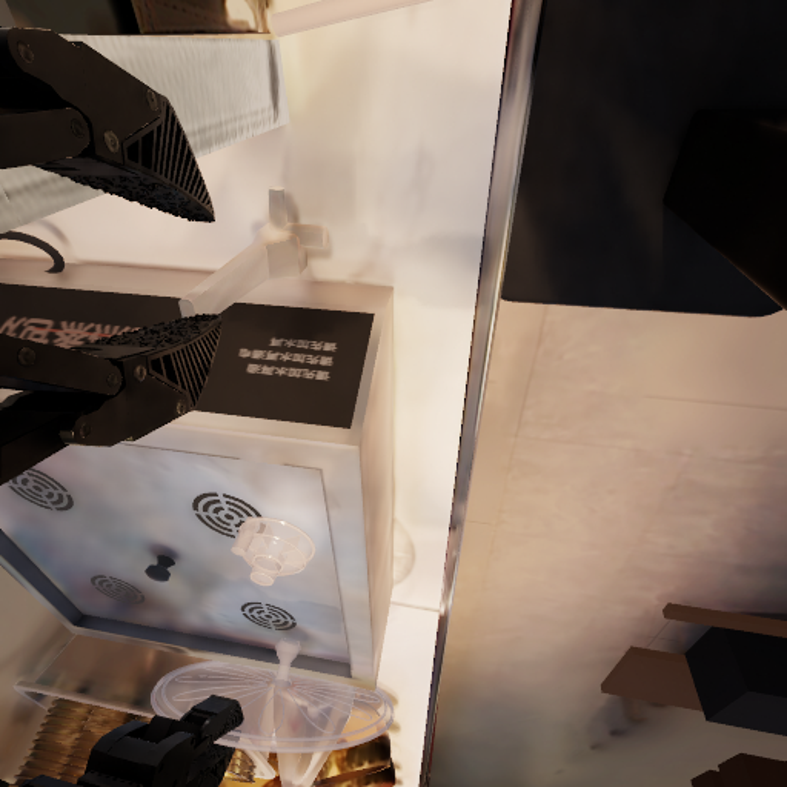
finger-to-small clear plastic fitting at (278, 554) gap:
287 millimetres.
three-part TCP move to the black power cord:
Left 237 millimetres, up 15 millimetres, forward 202 millimetres.
lateral and vertical fingertip move to the point at (29, 309):
Left 245 millimetres, down 29 millimetres.
the point at (94, 308) lateral displacement from the gripper axis:
Left 186 millimetres.
